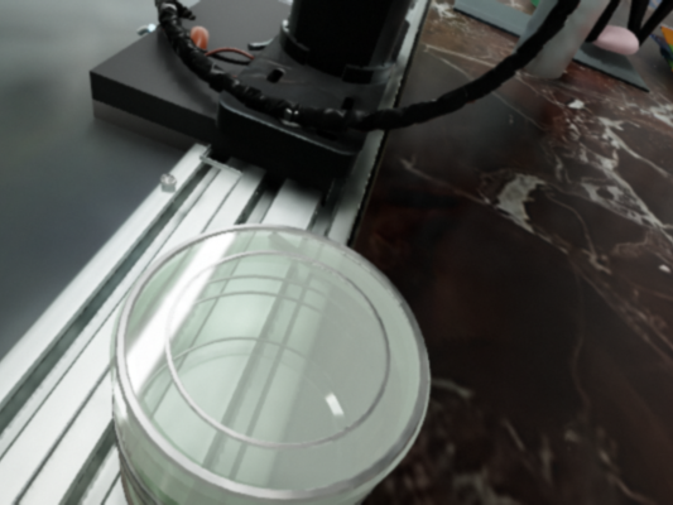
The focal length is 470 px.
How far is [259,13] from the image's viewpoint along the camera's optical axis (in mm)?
323

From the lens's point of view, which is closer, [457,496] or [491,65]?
[457,496]

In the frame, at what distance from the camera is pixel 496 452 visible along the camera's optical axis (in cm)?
16.8

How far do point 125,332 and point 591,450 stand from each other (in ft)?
0.57

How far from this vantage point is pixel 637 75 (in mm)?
525

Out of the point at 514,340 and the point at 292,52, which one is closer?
the point at 514,340

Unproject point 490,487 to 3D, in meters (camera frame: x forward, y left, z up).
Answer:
(0.159, -0.052, -0.079)

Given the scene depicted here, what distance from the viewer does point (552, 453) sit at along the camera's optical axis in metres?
0.17

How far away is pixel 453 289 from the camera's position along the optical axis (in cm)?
21.8

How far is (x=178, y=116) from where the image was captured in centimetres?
22.9

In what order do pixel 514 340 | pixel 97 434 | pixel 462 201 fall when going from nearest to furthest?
pixel 97 434
pixel 514 340
pixel 462 201

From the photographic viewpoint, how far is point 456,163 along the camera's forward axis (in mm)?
296

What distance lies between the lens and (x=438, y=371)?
185mm

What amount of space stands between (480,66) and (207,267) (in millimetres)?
389

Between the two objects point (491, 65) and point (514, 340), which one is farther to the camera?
point (491, 65)

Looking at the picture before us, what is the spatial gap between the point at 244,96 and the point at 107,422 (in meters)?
0.14

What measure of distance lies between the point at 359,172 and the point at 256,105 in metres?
0.07

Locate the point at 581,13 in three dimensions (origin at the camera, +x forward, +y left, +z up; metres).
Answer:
(0.399, -0.206, 0.201)

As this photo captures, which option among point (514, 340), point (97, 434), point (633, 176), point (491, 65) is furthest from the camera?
point (491, 65)

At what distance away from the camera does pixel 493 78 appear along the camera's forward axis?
0.668ft

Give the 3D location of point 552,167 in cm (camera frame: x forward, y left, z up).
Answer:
(32.8, -14.9, 5.9)

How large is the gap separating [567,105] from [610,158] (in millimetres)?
76

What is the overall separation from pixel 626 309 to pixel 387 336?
0.19 m
